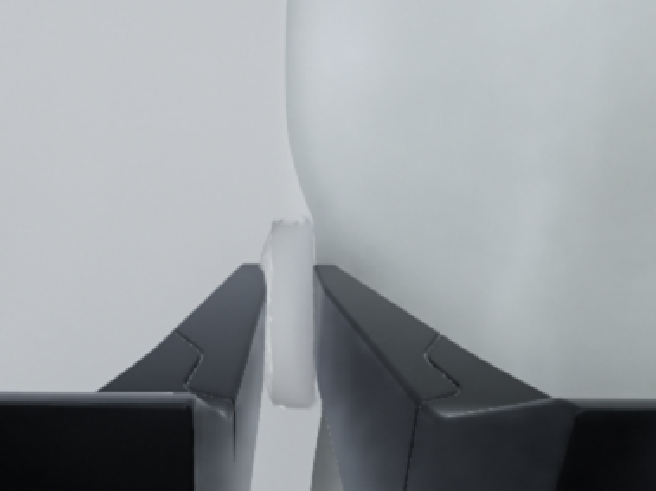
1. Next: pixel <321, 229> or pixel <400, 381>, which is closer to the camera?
Pixel <400, 381> is closest.
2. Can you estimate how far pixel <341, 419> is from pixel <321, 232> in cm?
Looks like 4.2 cm.
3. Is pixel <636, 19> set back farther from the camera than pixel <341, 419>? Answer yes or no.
yes
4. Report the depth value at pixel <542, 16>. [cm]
Roughly 12.9 cm from the viewpoint.
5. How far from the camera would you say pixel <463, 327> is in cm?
Pixel <463, 327> sits about 12.5 cm away.
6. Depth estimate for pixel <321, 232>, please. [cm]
Pixel <321, 232> sits about 12.1 cm away.
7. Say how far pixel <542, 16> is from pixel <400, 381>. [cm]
Best guess: 9.5 cm.
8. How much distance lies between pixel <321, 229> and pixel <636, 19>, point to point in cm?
Straight line: 8.0 cm.
